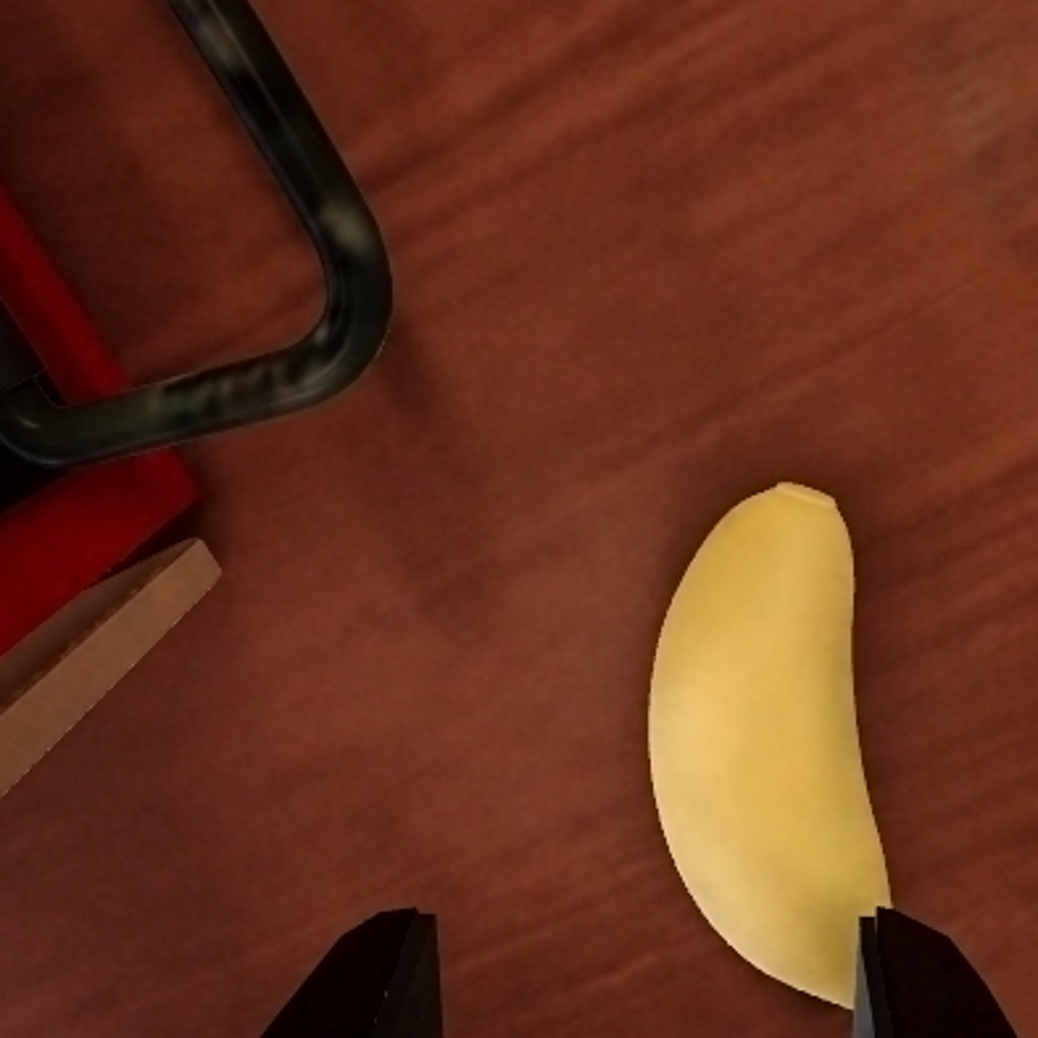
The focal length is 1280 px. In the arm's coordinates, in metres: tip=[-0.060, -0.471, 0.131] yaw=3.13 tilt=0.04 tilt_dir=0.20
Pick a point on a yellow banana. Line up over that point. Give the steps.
Yellow banana: pixel (754, 818)
Where the gripper would land: (656, 804)
Gap right in the image ≈ 0.015 m
Gap up in the image ≈ 0.005 m
Image right, in the arm's axes = (cos(yaw), sin(yaw)) = (cos(3.13), sin(3.13)) = (-1.000, 0.012)
Image up, in the arm's axes = (-sin(yaw), cos(yaw)) = (-0.012, -1.000)
Move = gap right × image right + gap up × image up = 0.015 × (-1.000, 0.012) + 0.005 × (-0.012, -1.000) = (-0.015, -0.005) m
Target = tip + move = (-0.060, -0.471) + (-0.015, -0.005) = (-0.075, -0.476) m
Distance to move = √((-0.015)² + (-0.005)²) = 0.016 m
Lined up before the move (within 0.02 m)? 0.016 < 0.02, so yes
